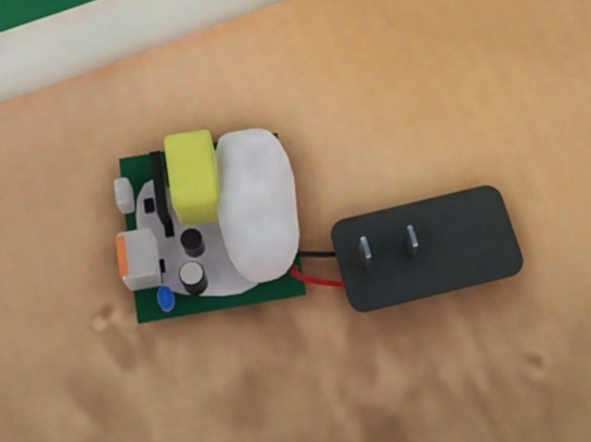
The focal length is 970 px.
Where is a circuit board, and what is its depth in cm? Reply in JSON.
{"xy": [176, 206], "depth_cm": 25.3}
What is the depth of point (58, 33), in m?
0.301
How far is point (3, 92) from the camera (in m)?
0.294
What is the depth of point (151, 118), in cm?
28.7
